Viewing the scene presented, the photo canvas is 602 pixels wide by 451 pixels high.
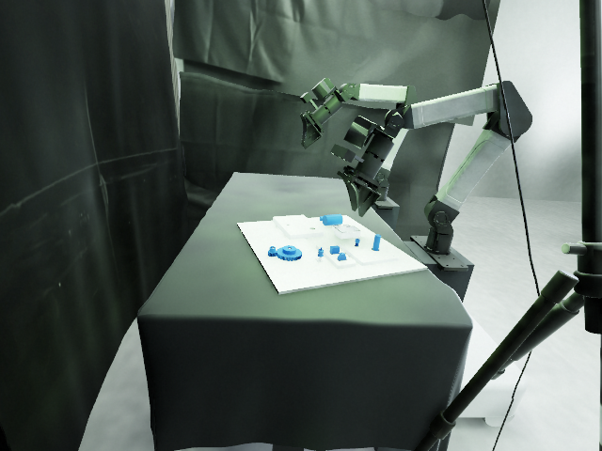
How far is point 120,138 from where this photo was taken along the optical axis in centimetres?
135.9

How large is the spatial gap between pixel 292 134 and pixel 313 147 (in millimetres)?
173

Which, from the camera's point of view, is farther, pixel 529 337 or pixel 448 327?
pixel 529 337

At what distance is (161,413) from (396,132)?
77.0 cm

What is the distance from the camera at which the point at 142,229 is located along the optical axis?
63.21 inches

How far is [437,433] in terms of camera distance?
58.6 centimetres

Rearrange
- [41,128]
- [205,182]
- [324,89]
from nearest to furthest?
1. [41,128]
2. [324,89]
3. [205,182]

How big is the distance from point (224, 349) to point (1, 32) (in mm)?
873

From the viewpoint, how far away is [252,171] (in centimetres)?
219.4

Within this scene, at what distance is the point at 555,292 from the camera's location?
0.45m

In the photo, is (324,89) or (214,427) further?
(324,89)

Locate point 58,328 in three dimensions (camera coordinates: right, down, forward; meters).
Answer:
(-0.696, 0.296, 0.885)

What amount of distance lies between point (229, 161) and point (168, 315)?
1.76 metres

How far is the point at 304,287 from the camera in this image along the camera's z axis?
0.62m

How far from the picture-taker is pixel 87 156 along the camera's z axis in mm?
1128

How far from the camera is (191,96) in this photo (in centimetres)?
195.8

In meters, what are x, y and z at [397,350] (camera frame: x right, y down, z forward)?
(0.176, 0.229, 0.562)

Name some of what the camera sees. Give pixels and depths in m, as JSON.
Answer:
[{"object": "white task board", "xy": [296, 228], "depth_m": 0.884}, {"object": "blue gear wheel", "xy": [284, 250], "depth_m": 0.733}]
